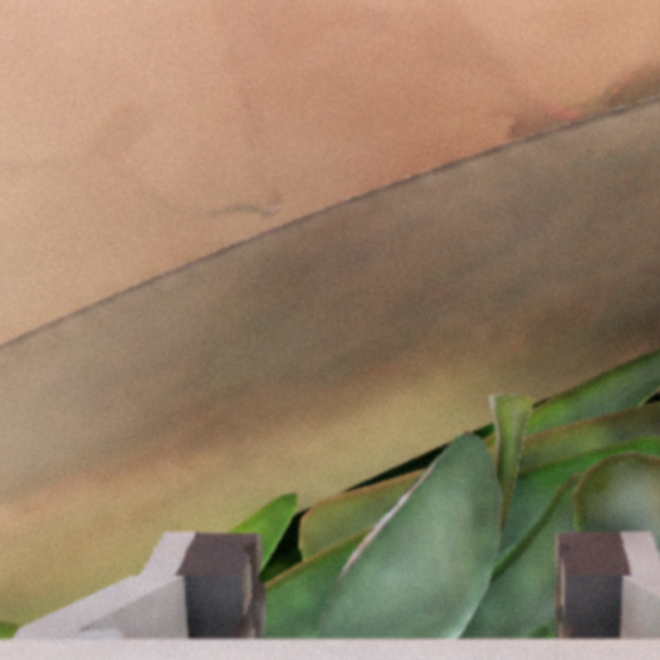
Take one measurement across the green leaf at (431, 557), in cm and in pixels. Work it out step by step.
Real size ≈ 2.1 cm
Edge pixels: (376, 524), (485, 590)
Size in pixels = √((485 − 376)² + (590 − 524)²) = 127 px
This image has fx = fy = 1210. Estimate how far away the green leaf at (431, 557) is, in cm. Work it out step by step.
Distance = focal length × real size ÷ size in pixels = 1210 × 2.1 ÷ 127 = 20.0 cm
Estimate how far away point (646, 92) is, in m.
0.19
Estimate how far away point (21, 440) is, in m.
0.19
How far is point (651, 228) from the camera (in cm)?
22.8
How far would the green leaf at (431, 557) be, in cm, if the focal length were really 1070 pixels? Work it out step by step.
Distance = focal length × real size ÷ size in pixels = 1070 × 2.1 ÷ 127 = 17.7 cm
